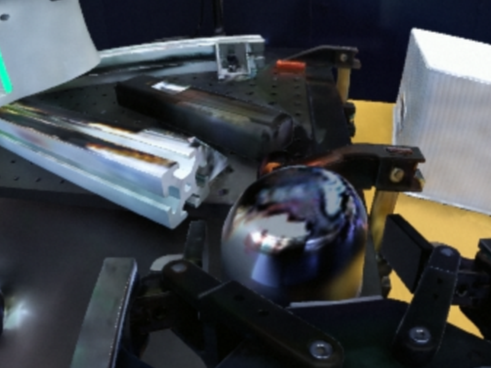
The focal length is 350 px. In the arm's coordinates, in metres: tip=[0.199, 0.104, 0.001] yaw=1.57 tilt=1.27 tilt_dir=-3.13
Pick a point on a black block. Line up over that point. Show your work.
Black block: at (209, 114)
Spot straight below the gripper: (289, 266)
Error right in the image ≈ -0.047 m
Error up in the image ≈ 0.120 m
Image right, in the arm's axes = (cos(yaw), sin(yaw)) = (cos(1.57), sin(1.57)) = (0.001, 1.000)
Image up, in the arm's axes = (-sin(yaw), cos(yaw)) = (-1.000, 0.001)
Move = error right · image right + error up · image up = -0.047 · (0.001, 1.000) + 0.120 · (-1.000, 0.001) = (-0.120, -0.047) m
New position = tip + move = (0.199, 0.104) + (-0.120, -0.047) = (0.079, 0.057) m
Length of the move = √((-0.120)² + (-0.047)²) = 0.129 m
Lined up to begin with (within 0.02 m)? 0.129 ≥ 0.02, so no
